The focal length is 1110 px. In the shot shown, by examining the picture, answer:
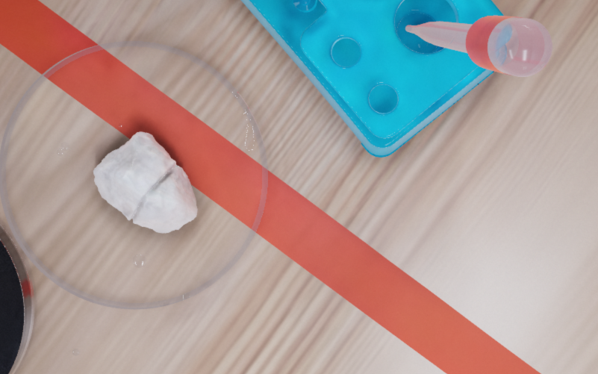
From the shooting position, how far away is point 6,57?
38.4cm

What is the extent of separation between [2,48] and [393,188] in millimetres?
143

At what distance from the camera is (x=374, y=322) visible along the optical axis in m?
0.387

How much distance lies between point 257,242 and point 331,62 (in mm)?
98

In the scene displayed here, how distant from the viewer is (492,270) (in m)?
0.384

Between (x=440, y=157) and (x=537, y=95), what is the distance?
39mm

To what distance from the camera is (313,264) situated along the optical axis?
1.267 feet

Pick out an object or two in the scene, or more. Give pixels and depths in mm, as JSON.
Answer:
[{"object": "dropper", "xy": [478, 39], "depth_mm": 232}]

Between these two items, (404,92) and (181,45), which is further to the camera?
(181,45)

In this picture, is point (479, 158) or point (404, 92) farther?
point (479, 158)

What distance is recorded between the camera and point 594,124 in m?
0.377

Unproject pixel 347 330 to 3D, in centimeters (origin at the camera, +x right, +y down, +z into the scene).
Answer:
(1.7, 5.0, 38.8)

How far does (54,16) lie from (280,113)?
8.4cm

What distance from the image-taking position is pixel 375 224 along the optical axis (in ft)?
1.260

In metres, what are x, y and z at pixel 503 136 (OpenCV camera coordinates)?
(0.070, -0.017, 0.379)

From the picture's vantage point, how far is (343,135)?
38.2cm

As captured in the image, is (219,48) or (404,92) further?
(219,48)

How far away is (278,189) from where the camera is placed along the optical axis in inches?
15.13
